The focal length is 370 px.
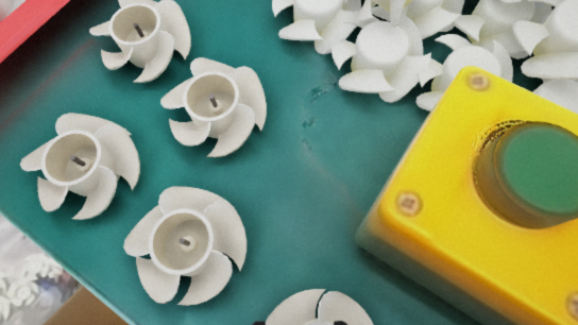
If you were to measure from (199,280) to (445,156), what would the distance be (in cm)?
10.4

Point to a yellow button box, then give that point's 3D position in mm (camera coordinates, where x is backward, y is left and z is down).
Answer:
(545, 219), at (-95, -67, 15)

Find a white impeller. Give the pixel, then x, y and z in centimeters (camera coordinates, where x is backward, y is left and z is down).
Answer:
[83,157], at (-16.8, 9.3, -0.2)

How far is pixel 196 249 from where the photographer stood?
151 millimetres

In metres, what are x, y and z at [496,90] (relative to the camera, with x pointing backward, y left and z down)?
(-0.122, -0.069, -0.024)

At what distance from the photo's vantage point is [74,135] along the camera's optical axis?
158 mm

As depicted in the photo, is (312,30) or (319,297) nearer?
(319,297)

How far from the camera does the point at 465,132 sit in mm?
118

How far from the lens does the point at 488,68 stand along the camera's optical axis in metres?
0.161

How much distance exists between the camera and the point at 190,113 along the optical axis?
15.8cm

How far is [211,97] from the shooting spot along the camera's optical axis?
0.529 feet

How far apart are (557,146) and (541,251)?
0.099ft

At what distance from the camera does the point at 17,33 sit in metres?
0.169

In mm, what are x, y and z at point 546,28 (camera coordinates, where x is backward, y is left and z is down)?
(-154, -109, -57)

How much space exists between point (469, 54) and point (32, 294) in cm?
76.1

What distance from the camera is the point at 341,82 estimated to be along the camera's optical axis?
180 millimetres

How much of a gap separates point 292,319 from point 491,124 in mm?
98

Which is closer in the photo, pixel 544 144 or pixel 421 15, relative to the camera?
pixel 544 144

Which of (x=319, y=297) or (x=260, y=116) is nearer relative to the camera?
(x=319, y=297)
